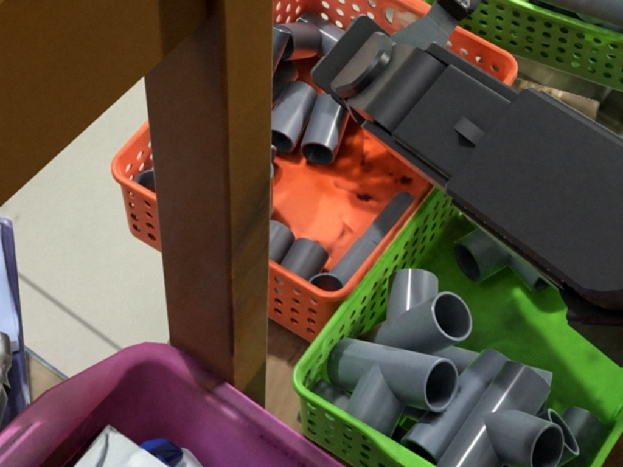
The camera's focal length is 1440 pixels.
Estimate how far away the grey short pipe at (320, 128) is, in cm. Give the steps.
Physical span ≈ 3.0 cm
Edge pixels: (308, 124), (342, 135)
Span in the image = √((342 − 308)² + (135 − 124)²) = 36 px
Depth = focal length × physical span / span in the image = 1440 × 3.0 / 36 = 120.0 cm
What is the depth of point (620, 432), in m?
0.99
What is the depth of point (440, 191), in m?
1.10
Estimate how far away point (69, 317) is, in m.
1.38
